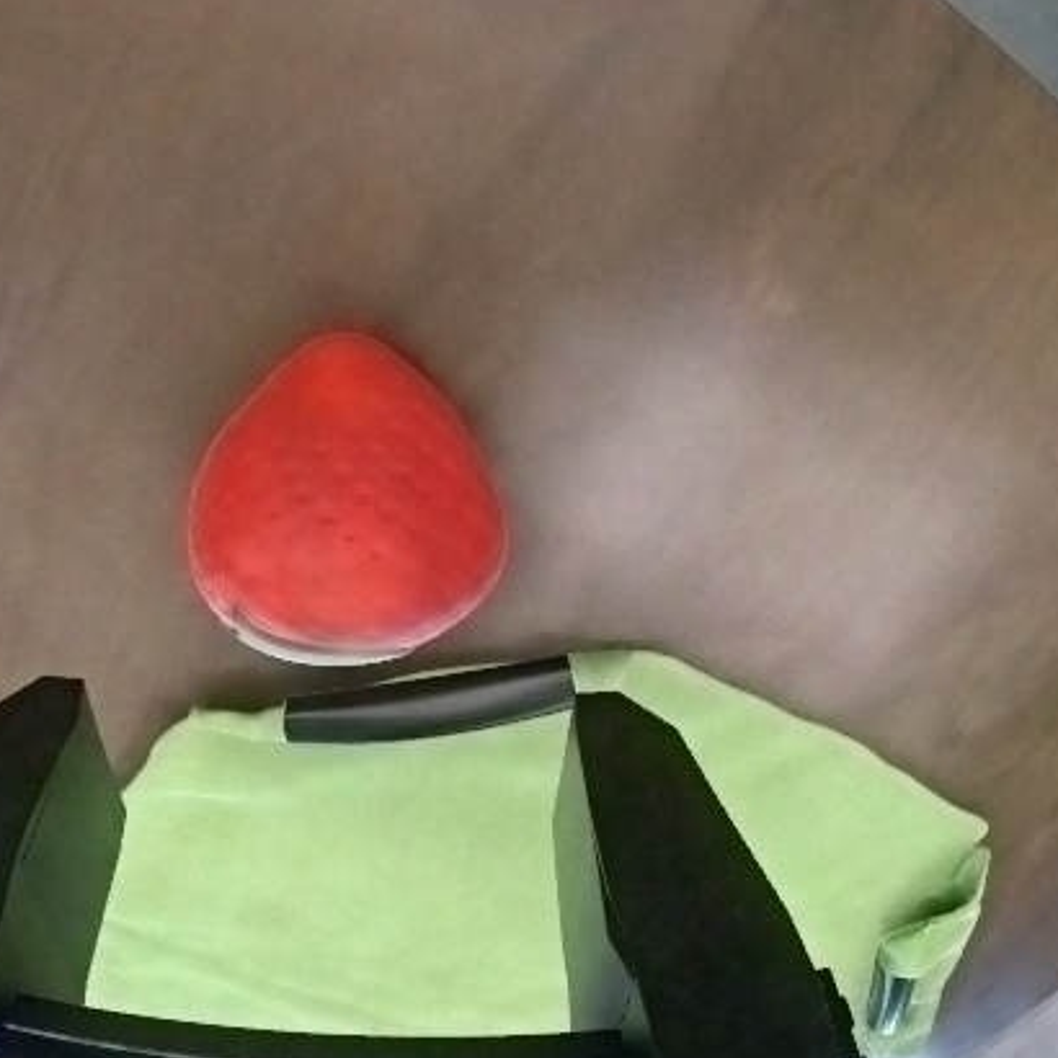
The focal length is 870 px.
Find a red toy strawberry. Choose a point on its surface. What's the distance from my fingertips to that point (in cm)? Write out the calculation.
Where the fingertips would meet: at (334, 770), depth ≈ 9.7 cm
Red toy strawberry: at (295, 535), depth ≈ 10.5 cm
Forward = object depth − fingertip depth = 10.5 − 9.7 = 0.8 cm
Right of the fingertips ≈ -0.5 cm
Down from the fingertips ≈ -2.7 cm
Straight-line distance = √(forward² + right² + down²) = √(0.8² + (-0.5)² + (-2.7)²) = 2.9 cm
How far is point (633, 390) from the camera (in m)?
0.133
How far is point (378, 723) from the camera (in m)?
0.150
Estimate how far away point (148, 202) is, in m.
0.121
